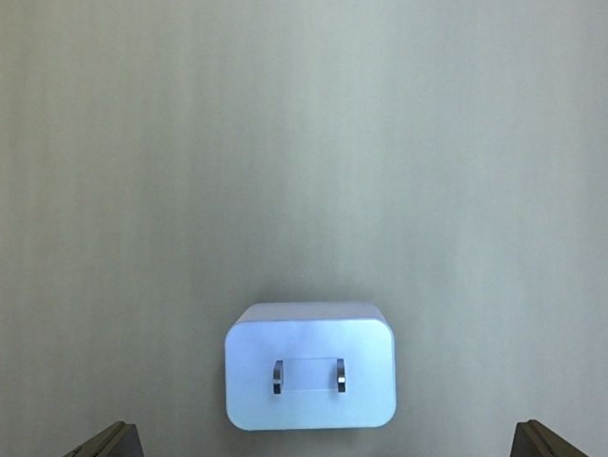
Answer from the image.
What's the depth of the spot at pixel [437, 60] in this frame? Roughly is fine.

10 inches

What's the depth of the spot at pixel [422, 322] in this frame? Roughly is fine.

10 inches

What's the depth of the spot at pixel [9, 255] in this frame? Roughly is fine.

10 inches

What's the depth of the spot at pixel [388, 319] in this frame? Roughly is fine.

10 inches

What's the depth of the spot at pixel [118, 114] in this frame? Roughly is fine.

10 inches

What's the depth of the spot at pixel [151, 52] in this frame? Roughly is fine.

10 inches

